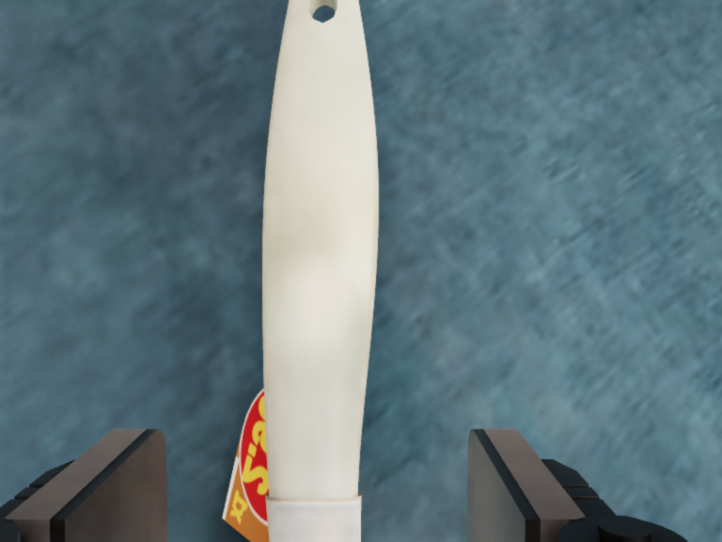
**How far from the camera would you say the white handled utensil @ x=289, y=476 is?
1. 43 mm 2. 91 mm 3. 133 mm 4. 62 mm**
3

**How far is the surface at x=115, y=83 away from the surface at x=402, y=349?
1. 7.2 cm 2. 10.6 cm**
2

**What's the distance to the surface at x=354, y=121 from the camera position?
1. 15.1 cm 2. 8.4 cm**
1

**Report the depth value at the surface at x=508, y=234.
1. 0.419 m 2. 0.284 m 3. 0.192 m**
3

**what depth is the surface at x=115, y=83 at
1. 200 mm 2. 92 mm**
1

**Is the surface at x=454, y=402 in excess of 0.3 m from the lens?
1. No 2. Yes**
1

